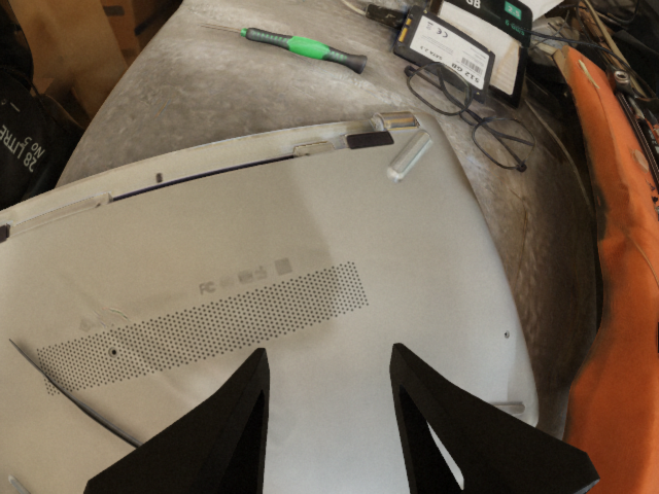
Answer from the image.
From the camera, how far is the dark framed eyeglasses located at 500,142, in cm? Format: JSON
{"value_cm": 22.7}
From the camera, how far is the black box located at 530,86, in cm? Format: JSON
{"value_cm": 28.5}
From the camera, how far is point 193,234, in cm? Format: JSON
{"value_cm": 13.4}
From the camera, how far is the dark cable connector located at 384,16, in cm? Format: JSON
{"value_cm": 24.1}
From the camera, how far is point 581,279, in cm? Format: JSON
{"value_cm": 22.9}
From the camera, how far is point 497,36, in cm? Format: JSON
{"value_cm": 24.7}
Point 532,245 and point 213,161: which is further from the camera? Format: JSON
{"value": "point 532,245"}
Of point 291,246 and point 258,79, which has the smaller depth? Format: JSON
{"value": "point 291,246"}
